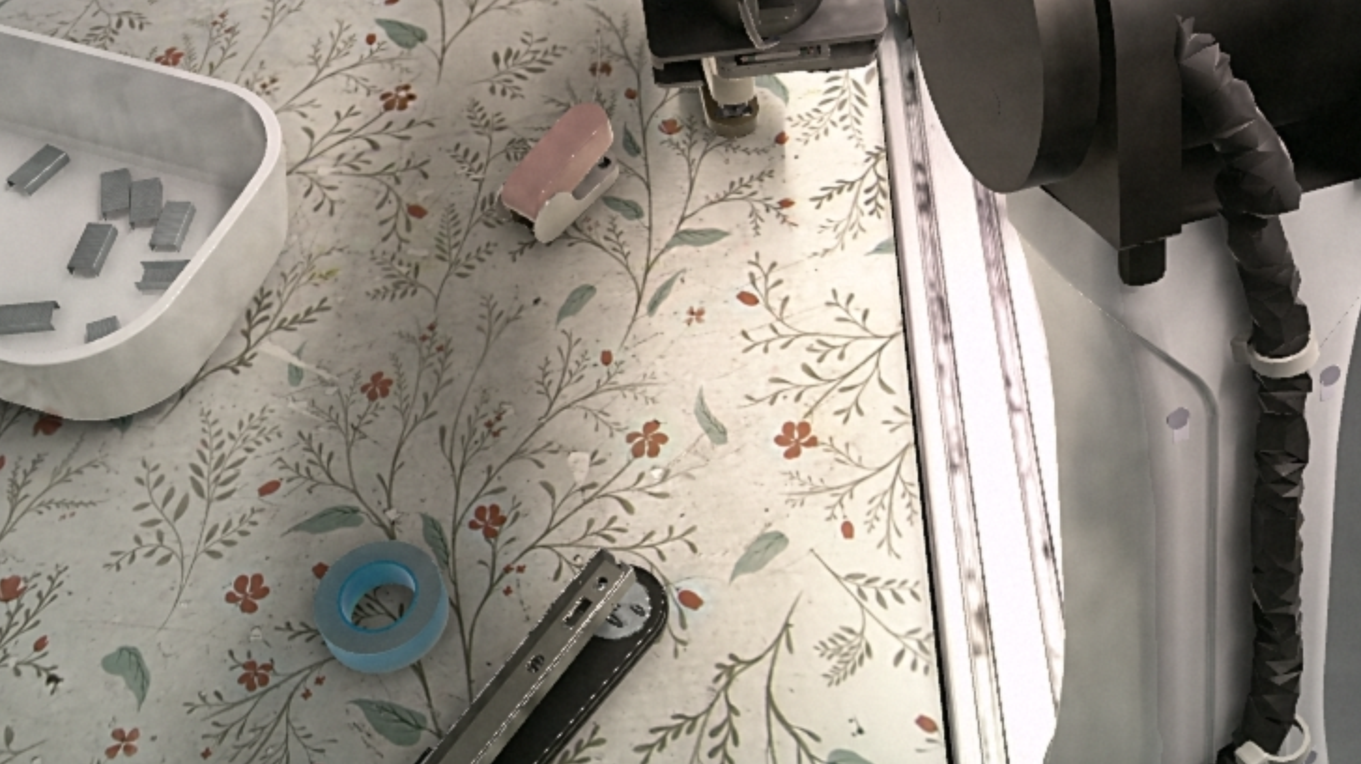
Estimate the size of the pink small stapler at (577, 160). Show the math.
Real size ≈ 6.4 cm
Edge pixels: (519, 223), (610, 125)
Size in pixels = √((610 - 519)² + (223 - 125)²) = 134 px
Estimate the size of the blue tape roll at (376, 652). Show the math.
Real size ≈ 5.1 cm
Edge pixels: (353, 549), (411, 664)
Size in pixels = √((411 - 353)² + (664 - 549)²) = 129 px
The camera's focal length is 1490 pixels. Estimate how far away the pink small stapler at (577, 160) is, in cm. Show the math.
Depth = focal length · real size / size in pixels = 1490 · 6.4 / 134 = 71.2 cm
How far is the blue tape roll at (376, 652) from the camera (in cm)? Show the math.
Depth = focal length · real size / size in pixels = 1490 · 5.1 / 129 = 58.9 cm
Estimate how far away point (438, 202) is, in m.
0.73
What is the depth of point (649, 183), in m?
0.74
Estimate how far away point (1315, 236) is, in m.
0.28
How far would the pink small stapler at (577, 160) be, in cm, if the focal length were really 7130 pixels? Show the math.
Depth = focal length · real size / size in pixels = 7130 · 6.4 / 134 = 340.5 cm
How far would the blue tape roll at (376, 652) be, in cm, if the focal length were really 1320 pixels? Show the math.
Depth = focal length · real size / size in pixels = 1320 · 5.1 / 129 = 52.2 cm
